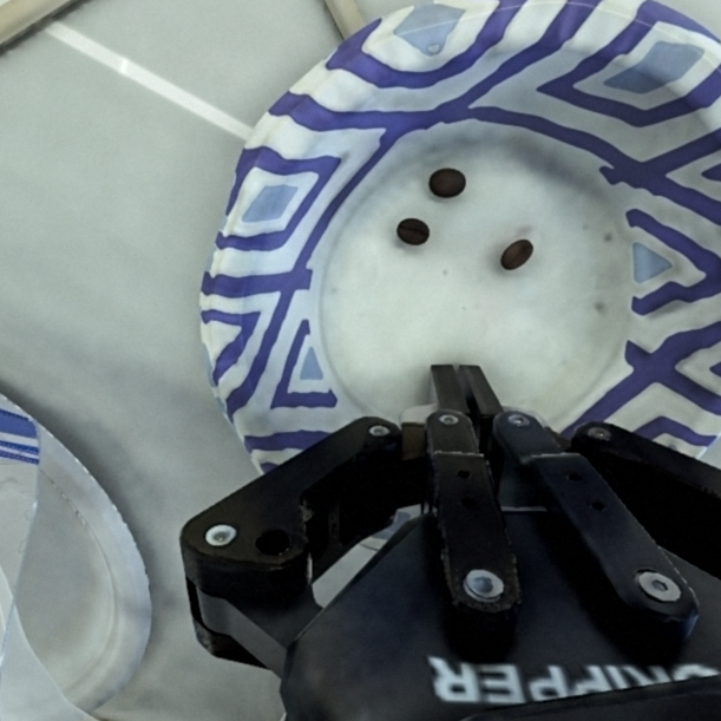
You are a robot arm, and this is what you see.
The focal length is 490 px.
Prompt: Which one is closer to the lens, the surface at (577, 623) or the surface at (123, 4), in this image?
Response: The surface at (577, 623).

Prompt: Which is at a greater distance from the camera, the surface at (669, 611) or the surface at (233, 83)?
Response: The surface at (233, 83).

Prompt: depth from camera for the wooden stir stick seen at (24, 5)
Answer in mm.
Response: 132 millimeters.

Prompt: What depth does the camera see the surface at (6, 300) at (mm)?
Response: 164 millimeters.

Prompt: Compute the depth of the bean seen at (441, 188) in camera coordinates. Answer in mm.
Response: 144 millimeters.

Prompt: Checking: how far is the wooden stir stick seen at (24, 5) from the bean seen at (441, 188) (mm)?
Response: 118 millimeters.

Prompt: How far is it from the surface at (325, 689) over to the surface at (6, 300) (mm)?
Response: 165 millimeters.

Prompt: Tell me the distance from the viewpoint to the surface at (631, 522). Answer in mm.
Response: 85 millimeters.

